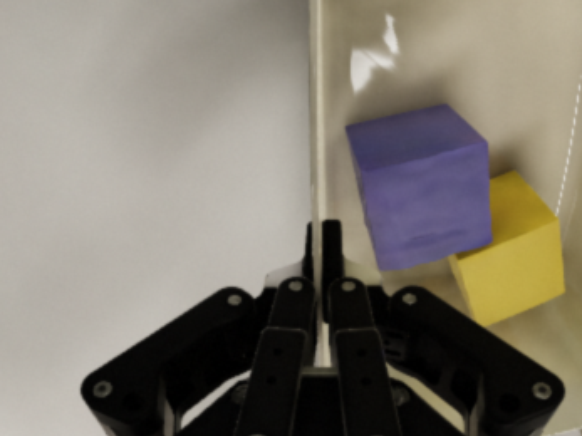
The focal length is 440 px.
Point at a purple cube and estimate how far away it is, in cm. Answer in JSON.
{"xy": [398, 171], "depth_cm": 19.6}
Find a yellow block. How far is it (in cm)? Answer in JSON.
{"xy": [502, 292], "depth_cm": 23.5}
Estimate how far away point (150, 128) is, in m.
0.259
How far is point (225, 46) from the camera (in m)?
0.239
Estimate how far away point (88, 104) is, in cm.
24.9
